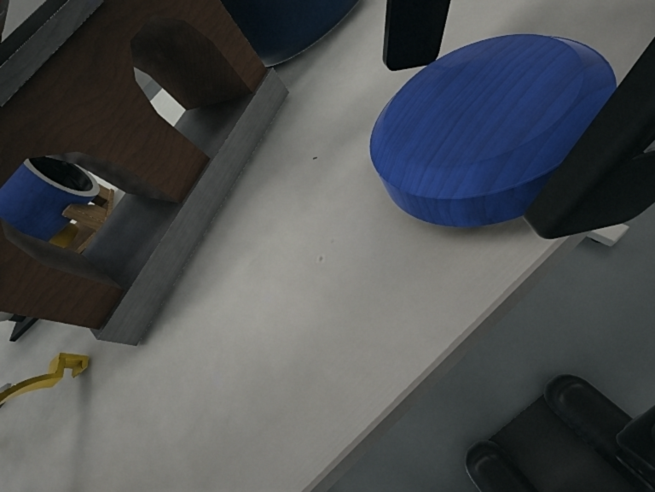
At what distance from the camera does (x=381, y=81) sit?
0.545ft

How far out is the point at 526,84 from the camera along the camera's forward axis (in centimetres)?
7.0

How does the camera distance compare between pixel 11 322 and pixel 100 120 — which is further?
pixel 11 322

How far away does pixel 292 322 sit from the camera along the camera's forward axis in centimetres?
11.7

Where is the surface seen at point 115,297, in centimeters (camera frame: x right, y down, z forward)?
(-12.0, 2.9, 15.3)

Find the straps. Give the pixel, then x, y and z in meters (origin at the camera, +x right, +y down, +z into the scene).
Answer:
[55, 372], at (-0.168, 0.078, 0.166)

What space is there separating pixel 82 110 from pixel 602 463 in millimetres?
903

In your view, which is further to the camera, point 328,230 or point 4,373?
point 4,373

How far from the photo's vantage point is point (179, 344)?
0.147m

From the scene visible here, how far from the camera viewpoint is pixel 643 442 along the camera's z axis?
275 millimetres

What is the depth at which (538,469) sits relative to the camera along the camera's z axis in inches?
22.01

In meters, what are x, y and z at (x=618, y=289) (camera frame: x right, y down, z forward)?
(0.680, 0.102, 0.629)

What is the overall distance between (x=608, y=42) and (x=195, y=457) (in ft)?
0.765

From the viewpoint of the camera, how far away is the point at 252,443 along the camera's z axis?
0.102 meters

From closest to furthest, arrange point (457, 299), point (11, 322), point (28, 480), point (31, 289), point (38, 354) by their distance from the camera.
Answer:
point (457, 299)
point (31, 289)
point (28, 480)
point (38, 354)
point (11, 322)

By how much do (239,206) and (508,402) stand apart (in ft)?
2.531

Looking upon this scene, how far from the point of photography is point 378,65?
176 mm
